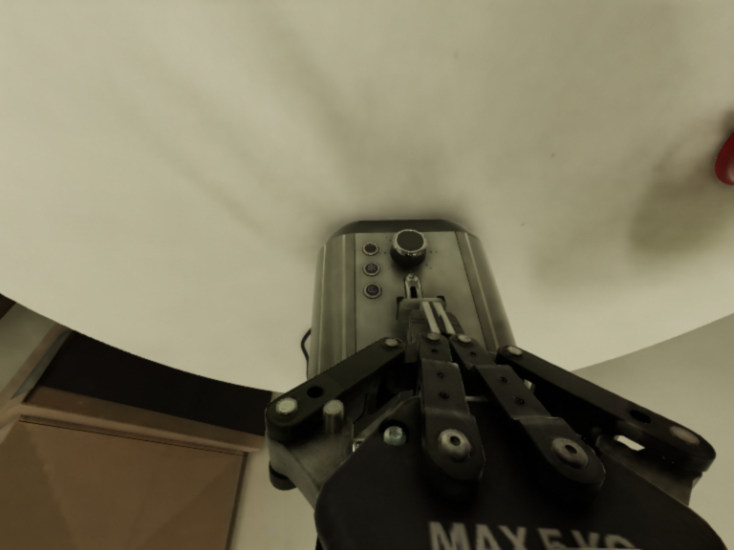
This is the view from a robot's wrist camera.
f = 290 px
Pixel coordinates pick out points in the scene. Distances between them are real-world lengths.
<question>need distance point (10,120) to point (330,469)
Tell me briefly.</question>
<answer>The estimated distance from point (330,469) to point (10,120) is 0.282 m.</answer>
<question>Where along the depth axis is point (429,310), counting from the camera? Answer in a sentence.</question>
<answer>The distance between the camera and point (429,310) comes out to 0.151 m.</answer>
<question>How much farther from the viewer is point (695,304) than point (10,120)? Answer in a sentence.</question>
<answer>Compared with point (10,120), point (695,304) is farther from the lens by 0.187 m.</answer>
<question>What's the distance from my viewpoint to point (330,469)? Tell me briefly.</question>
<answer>The depth of point (330,469) is 0.074 m.</answer>
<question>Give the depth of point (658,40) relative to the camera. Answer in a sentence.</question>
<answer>In this image, the depth of point (658,40) is roughly 0.164 m.</answer>
